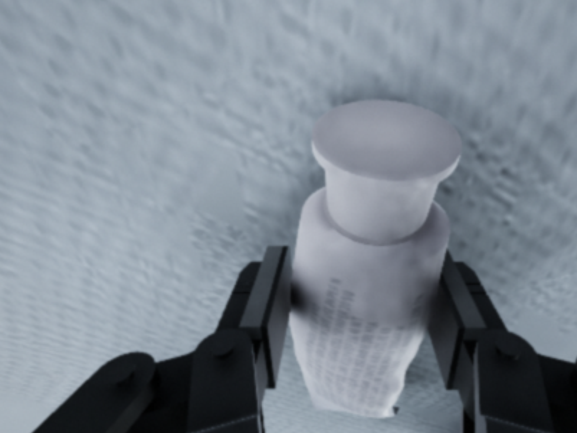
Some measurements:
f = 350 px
<question>How far into the scene is the white tube @ (364, 360), counting from the camera?</question>
<answer>11.0cm</answer>
<question>How far into the scene is the spot at pixel (449, 62), counting from the camera?</question>
<answer>8.3cm</answer>
<question>How far into the scene is the spot at pixel (472, 89), counting from the camera?</question>
<answer>8.7cm</answer>
<question>How far into the scene is the spot at pixel (563, 150), counting from the camera?</question>
<answer>9.4cm</answer>
